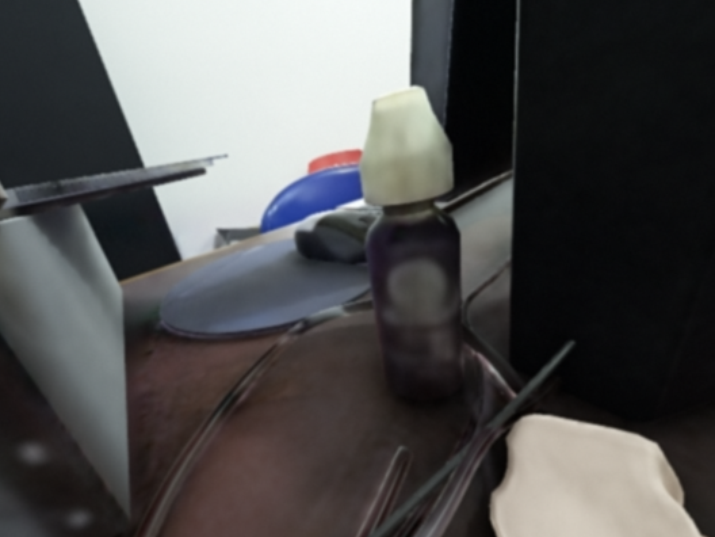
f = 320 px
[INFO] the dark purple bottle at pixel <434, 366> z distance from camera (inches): 4.9
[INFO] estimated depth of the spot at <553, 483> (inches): 3.3
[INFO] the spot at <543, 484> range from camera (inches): 3.3
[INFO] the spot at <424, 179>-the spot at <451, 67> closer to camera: spot at <424, 179>
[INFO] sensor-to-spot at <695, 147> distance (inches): 3.6
